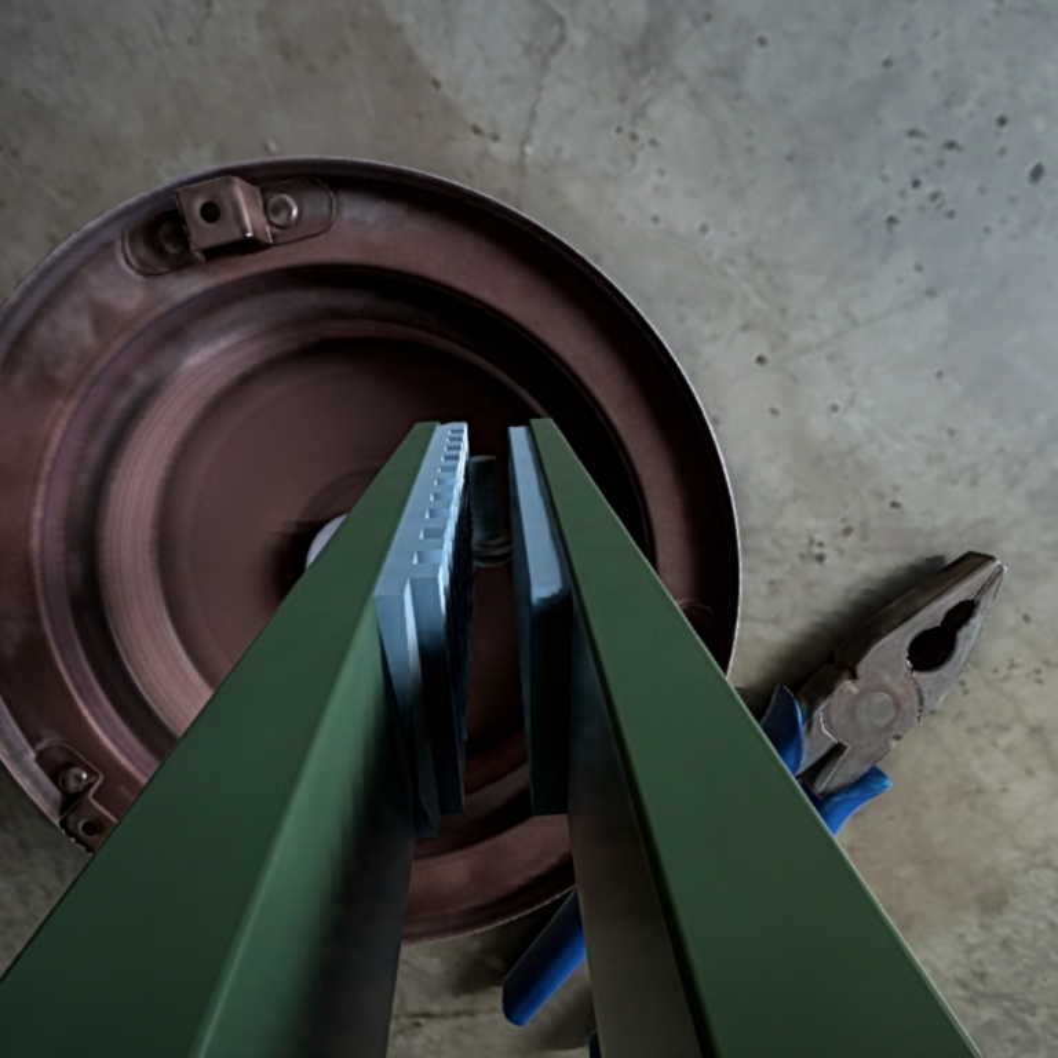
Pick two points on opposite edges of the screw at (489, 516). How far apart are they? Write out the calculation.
Physical size ≈ 1.6 cm
Edge pixels: (487, 456), (492, 566)
Apparent size = √((492 − 487)² + (566 − 456)²) = 110 px
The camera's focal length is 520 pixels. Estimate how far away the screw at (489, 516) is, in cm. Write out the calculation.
Distance from the camera = focal length × physical size / apparent size = 520 × 1.6 / 110 = 7.6 cm
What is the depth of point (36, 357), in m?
0.121
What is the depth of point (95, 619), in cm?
13.9
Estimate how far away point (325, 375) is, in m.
0.147
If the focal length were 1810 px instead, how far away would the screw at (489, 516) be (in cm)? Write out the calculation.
Distance from the camera = focal length × physical size / apparent size = 1810 × 1.6 / 110 = 26.3 cm
